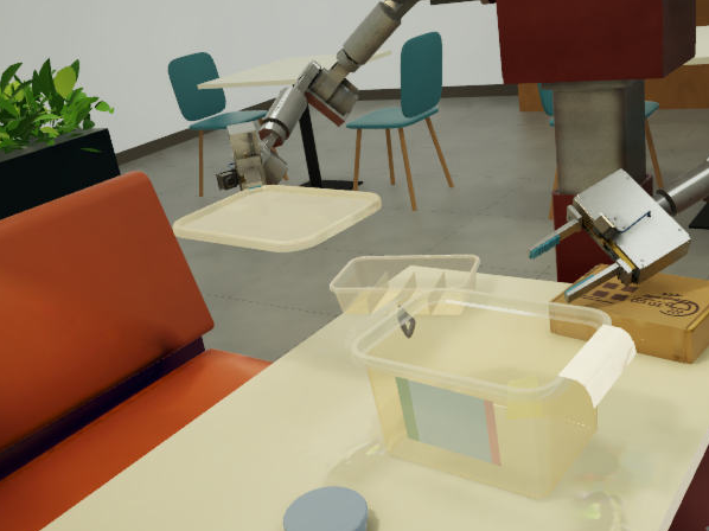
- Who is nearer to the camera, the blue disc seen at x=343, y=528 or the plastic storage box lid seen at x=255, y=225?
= blue disc
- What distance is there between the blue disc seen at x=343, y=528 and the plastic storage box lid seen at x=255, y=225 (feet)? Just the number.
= 1.4
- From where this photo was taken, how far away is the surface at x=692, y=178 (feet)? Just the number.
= 3.6
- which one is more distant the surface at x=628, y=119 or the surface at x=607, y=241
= surface at x=628, y=119
